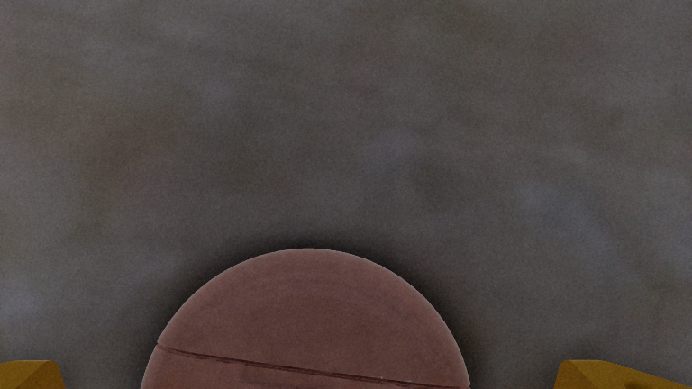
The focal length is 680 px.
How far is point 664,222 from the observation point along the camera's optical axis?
0.401ft

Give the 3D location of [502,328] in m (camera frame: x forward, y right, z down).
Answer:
(0.119, 0.028, 0.024)

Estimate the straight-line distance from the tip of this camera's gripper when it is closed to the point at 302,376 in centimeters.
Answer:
0.4

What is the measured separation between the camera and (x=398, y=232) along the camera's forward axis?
0.120 metres

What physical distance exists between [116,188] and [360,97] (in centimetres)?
4.6

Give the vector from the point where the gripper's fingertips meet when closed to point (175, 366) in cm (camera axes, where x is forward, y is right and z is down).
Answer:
(0.3, -1.9, -0.2)

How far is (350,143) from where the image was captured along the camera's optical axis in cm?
12.1

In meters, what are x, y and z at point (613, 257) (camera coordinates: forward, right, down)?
(0.121, 0.048, 0.011)

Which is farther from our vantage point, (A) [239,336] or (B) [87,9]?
(B) [87,9]

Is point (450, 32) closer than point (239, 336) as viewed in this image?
No

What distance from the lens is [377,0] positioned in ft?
0.408

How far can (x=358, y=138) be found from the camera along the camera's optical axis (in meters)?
0.121

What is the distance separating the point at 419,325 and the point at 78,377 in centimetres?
6.0

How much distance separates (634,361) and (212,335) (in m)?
0.075

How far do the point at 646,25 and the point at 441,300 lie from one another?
6.4 cm

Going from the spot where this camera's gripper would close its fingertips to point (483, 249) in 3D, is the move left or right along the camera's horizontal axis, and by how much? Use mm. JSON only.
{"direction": "right", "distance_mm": 29}

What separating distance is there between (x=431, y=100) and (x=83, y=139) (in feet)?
0.205

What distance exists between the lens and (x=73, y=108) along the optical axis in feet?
0.393

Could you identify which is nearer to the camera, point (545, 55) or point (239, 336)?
point (239, 336)

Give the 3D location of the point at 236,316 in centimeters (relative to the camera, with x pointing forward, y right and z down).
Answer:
(9.6, -1.6, 1.7)

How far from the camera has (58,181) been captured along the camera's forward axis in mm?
118

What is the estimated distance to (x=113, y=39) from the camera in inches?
4.78

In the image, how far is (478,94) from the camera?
0.123 m
